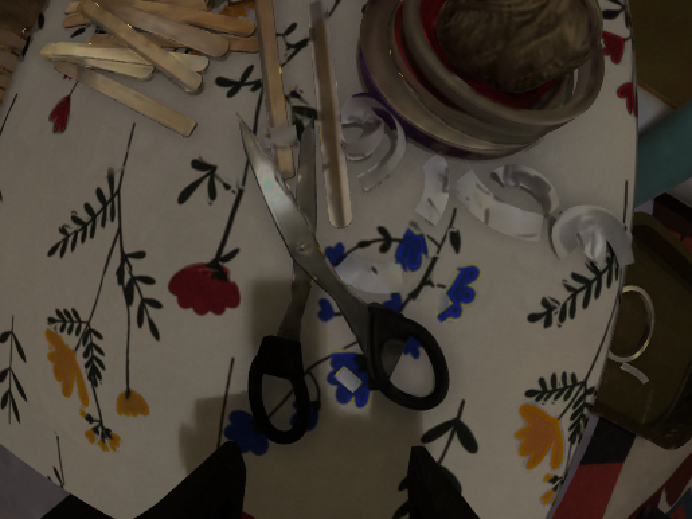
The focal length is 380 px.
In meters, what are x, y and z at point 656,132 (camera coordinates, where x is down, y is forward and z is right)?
(-0.076, 0.167, 0.184)

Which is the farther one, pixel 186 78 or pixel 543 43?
pixel 186 78

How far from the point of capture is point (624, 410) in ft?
1.069

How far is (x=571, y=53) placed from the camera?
9.7 cm

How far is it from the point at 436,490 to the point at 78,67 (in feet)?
0.771

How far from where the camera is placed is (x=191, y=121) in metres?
0.150

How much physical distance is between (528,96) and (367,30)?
0.068 meters

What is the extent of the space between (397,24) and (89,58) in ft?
0.511

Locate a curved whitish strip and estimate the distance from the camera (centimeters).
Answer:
(430, 206), 14.6 centimeters

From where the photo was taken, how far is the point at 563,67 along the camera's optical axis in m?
0.103

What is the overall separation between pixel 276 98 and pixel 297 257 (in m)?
0.066

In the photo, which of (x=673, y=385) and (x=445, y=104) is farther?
(x=673, y=385)

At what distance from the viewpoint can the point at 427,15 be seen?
0.409 feet

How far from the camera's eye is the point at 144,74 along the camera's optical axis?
149mm

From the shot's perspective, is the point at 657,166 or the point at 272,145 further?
the point at 657,166

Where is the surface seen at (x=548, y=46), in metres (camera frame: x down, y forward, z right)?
(-0.067, 0.096, 0.064)

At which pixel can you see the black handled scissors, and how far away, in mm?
(300, 223), 147 mm

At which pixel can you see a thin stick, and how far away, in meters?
(331,162), 0.148 meters

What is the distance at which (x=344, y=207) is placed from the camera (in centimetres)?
14.8

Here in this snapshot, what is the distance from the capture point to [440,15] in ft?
0.357
